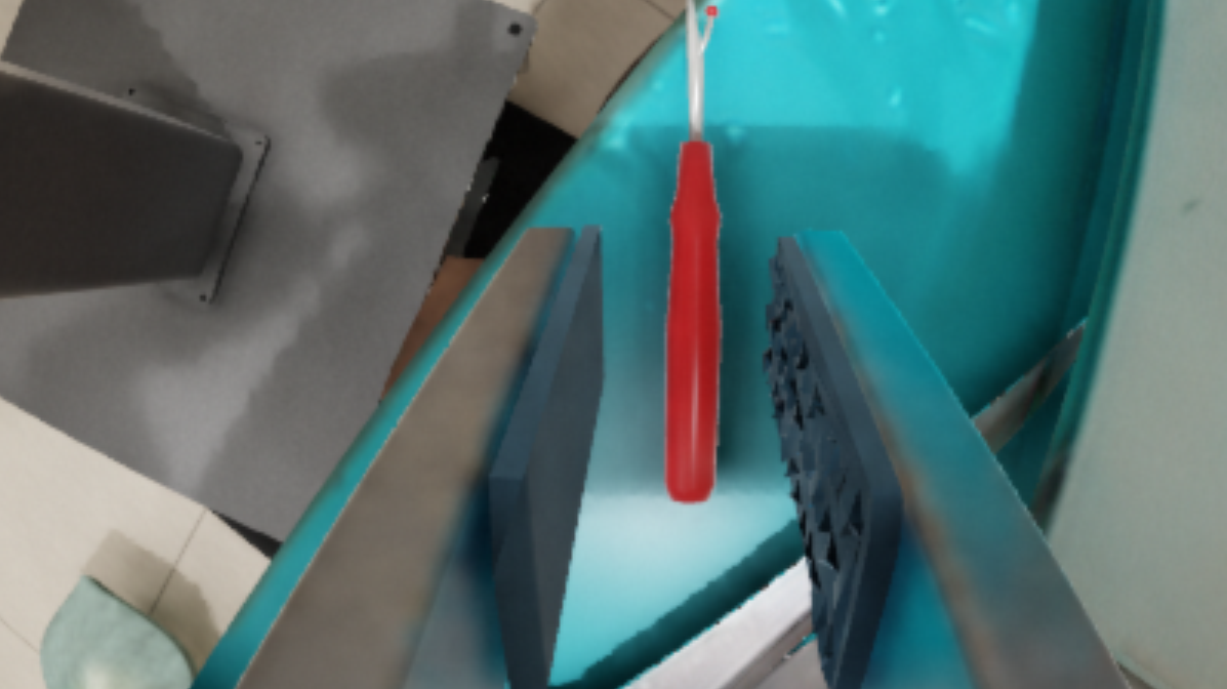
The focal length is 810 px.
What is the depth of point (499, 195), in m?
1.002
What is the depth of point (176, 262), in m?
0.642
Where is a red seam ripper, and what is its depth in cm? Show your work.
Position in the image: (705, 216)
Opposite edges: (689, 503), (697, 21)
Apparent size = sqrt((697 - 689)**2 + (503 - 21)**2) = 482 px
Real size ~ 7.4 cm
Distance = focal length * real size / apparent size = 810 * 7.4 / 482 = 12.4 cm
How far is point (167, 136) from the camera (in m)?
0.542
